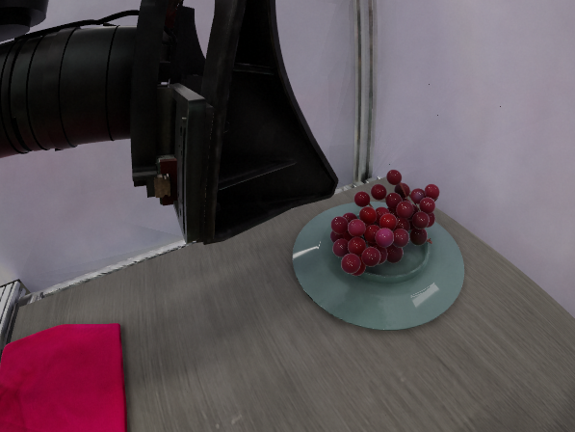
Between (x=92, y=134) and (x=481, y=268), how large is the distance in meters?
0.385

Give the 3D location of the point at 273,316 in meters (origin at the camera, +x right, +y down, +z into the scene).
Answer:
(-0.015, 0.102, 0.254)

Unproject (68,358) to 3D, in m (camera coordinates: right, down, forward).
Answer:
(-0.253, 0.163, 0.196)

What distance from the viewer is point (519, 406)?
124 mm

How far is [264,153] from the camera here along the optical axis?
10.8 centimetres

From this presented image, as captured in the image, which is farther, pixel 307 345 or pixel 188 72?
pixel 307 345

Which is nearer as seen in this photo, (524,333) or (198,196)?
(198,196)

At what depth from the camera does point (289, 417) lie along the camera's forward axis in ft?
0.558

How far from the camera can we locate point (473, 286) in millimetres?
245

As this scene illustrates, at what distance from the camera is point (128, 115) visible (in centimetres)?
8.9

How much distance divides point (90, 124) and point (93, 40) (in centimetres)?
3.6

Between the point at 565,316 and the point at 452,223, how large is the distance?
0.222m

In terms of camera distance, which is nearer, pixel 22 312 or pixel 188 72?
pixel 188 72

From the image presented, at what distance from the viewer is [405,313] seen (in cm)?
23.0

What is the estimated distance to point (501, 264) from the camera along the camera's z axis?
10.25 inches

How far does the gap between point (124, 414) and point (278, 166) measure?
256 millimetres

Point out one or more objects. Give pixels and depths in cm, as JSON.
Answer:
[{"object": "red cloth", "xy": [82, 418], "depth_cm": 14.4}]

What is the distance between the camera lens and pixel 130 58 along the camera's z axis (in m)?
0.077
